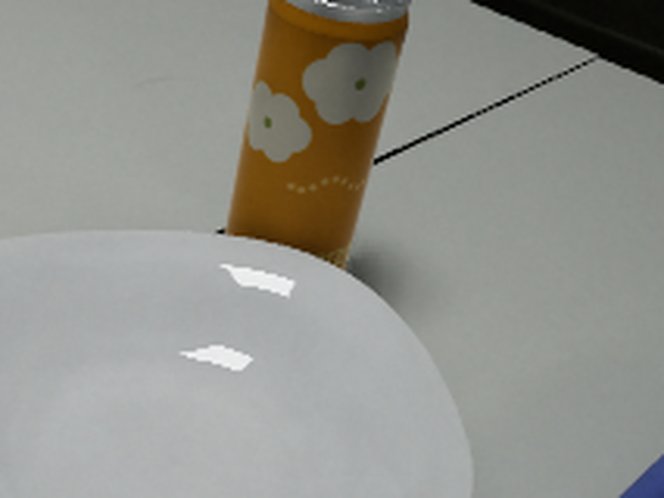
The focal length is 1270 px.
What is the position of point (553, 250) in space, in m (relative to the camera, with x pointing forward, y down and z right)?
(0.678, 0.002, 0.112)

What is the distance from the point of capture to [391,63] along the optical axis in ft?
1.720

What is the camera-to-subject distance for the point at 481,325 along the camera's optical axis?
1.982ft

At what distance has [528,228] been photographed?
0.693 metres

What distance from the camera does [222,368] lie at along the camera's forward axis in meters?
0.525

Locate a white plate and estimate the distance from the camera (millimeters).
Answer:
(144,387), 507 millimeters

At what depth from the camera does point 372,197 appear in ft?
2.260

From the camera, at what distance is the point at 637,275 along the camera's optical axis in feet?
2.207

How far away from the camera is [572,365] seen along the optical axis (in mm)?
591

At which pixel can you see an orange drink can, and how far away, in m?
[338,76], 0.513 m

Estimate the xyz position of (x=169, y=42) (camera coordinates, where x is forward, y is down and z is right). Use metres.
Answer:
(0.814, -0.132, -0.104)

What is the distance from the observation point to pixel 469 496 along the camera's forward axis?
43.6 centimetres
